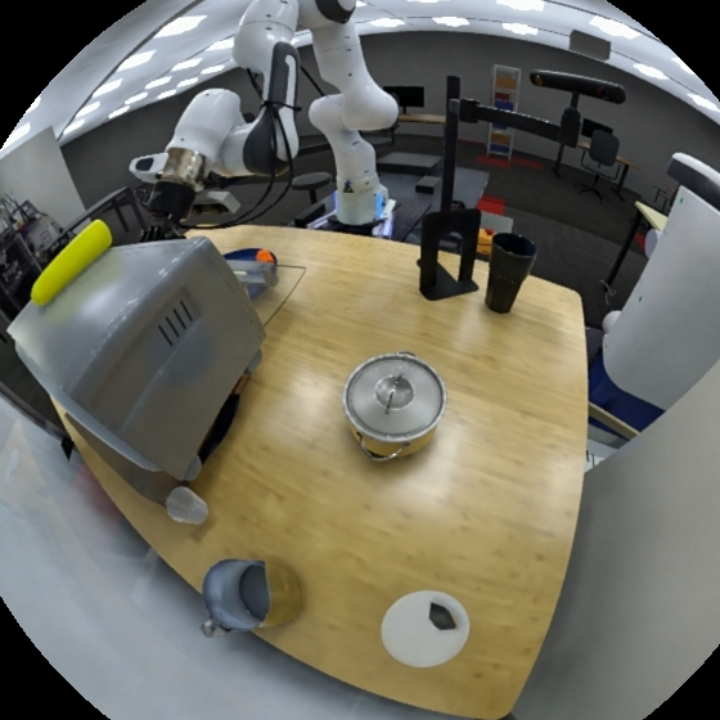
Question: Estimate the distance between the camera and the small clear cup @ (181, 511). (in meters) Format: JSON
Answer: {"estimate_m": 0.304}

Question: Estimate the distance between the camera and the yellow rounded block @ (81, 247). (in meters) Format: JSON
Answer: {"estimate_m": 0.256}

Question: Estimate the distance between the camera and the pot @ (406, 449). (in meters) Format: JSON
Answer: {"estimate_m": 0.328}

